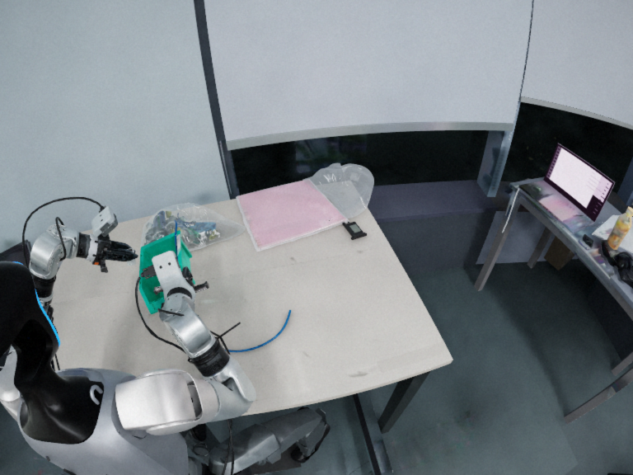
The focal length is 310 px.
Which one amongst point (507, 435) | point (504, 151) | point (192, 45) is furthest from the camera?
point (504, 151)

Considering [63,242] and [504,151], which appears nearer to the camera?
[63,242]

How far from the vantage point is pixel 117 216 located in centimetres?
123.8

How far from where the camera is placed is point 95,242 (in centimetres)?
49.4

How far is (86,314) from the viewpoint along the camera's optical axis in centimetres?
72.3

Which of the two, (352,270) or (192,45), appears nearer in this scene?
(352,270)

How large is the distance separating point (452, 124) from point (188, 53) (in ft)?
3.873

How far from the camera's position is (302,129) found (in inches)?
48.43

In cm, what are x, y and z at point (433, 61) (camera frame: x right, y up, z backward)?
(49.4, 73.9, -107.1)

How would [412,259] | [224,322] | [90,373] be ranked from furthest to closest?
[412,259]
[224,322]
[90,373]

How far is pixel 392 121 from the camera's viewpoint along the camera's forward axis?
48.99 inches

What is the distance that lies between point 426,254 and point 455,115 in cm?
82.1

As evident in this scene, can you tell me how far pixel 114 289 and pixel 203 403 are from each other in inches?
26.88

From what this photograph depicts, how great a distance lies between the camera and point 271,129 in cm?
121.0

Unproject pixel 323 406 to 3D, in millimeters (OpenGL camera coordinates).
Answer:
(32, -769, -1241)

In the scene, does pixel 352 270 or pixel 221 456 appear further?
pixel 352 270

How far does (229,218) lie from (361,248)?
0.475 m

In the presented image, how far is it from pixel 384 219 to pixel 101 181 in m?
1.361

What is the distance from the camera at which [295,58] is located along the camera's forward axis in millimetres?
1028

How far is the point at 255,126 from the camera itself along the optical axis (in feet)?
3.916

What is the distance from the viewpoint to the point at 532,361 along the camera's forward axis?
1.276m

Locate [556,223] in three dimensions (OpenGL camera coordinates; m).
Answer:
(1.014, 0.057, -1.010)

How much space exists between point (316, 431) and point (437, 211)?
120.8cm
